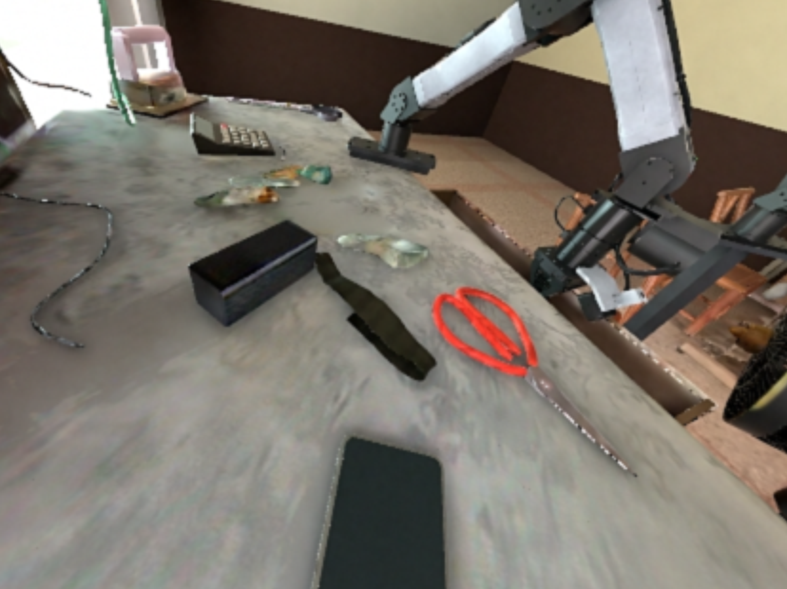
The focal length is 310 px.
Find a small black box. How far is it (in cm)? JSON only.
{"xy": [289, 255], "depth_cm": 31.3}
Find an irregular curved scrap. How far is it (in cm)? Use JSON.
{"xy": [367, 244], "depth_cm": 41.1}
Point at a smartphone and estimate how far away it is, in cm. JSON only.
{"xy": [375, 500], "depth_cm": 19.5}
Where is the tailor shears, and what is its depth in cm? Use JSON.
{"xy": [318, 109], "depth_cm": 88.4}
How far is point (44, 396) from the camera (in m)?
0.219
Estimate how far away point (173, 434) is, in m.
0.215
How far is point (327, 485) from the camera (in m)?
0.207
